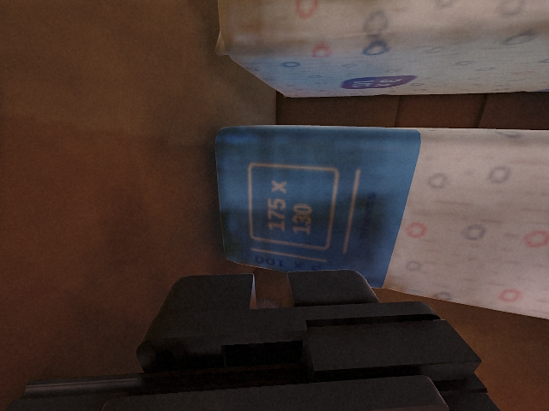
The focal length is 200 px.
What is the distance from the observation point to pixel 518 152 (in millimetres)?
76

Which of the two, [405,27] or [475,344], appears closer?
[405,27]

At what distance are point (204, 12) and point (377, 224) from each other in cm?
12.8

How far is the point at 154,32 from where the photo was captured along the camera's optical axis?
7.0cm

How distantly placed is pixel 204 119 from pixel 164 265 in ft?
0.235

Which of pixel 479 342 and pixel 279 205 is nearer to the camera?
pixel 279 205

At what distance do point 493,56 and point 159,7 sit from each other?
5.22 inches

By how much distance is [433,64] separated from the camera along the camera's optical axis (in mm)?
100

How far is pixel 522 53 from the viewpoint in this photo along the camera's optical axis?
82 millimetres

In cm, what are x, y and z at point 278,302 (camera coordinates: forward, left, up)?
(17.2, -0.3, -8.2)

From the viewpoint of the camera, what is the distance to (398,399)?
0.095 ft

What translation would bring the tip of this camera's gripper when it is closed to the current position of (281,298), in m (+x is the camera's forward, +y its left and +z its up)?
(0.023, -0.013, -0.007)

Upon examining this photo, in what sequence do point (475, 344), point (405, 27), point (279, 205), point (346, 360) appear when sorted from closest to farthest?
point (346, 360) → point (405, 27) → point (279, 205) → point (475, 344)

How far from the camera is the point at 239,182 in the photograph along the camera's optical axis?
10.8 centimetres

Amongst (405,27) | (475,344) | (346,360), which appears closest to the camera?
(346,360)

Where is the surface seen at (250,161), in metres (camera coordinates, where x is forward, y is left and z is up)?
(0.102, 0.012, 0.022)

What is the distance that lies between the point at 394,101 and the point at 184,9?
0.660ft

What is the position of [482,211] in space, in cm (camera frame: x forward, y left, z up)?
(8.5, -8.7, -0.2)

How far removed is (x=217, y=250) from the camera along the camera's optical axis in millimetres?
129

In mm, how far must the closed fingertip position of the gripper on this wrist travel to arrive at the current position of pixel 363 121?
203

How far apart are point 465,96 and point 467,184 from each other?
179 millimetres

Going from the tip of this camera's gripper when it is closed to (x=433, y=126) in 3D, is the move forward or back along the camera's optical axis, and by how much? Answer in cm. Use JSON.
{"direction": "forward", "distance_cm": 5.5}

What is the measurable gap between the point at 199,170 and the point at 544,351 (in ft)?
0.812

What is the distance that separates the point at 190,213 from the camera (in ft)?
0.325

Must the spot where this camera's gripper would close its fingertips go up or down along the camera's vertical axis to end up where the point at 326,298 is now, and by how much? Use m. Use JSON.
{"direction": "up", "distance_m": 0.053}

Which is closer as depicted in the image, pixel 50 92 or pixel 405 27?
pixel 50 92

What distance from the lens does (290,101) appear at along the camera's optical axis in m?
0.229
